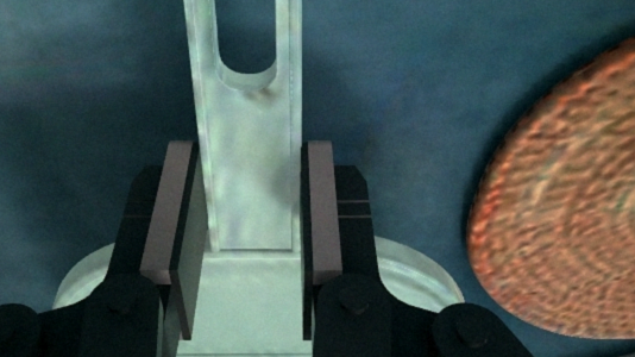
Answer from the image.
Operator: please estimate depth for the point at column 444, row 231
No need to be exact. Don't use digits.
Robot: Twenty-four centimetres.
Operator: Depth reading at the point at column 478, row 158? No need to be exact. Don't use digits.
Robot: Twenty-two centimetres.
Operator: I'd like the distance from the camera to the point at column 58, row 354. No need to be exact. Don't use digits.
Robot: Ten centimetres.
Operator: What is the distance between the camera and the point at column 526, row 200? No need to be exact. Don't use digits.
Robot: Twenty-two centimetres.
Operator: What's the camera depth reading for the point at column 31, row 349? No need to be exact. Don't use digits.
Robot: Ten centimetres.
